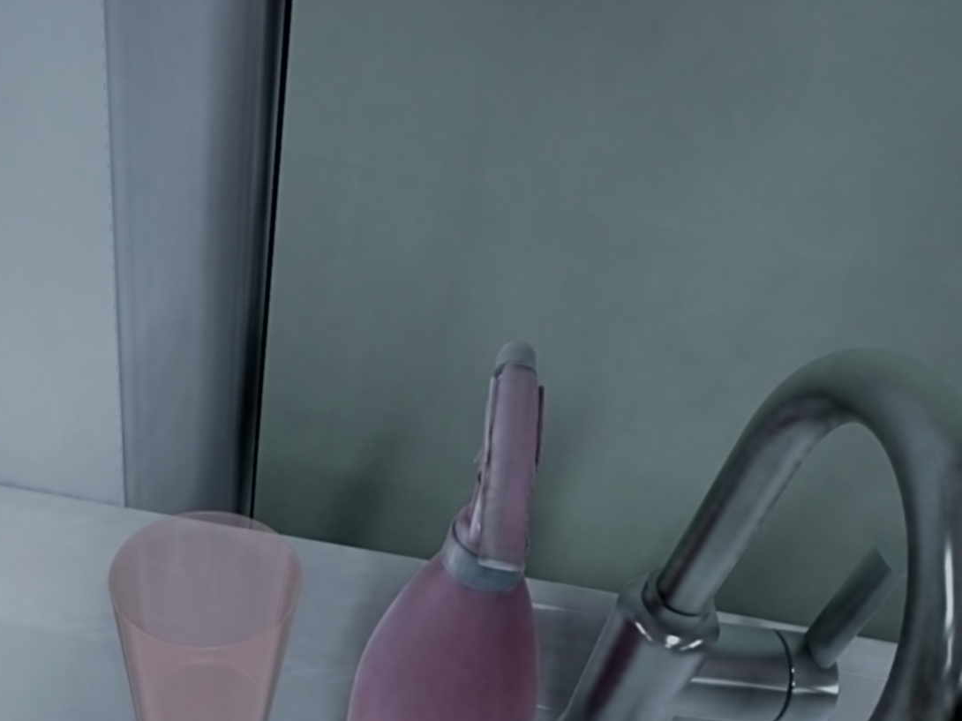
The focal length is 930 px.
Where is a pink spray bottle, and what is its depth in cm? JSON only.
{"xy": [469, 698], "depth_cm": 36.6}
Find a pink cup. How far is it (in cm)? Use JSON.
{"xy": [233, 612], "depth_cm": 44.8}
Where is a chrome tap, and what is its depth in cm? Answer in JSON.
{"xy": [697, 666], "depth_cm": 39.1}
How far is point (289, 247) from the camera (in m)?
0.515
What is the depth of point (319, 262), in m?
0.518
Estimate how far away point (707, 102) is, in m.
0.439
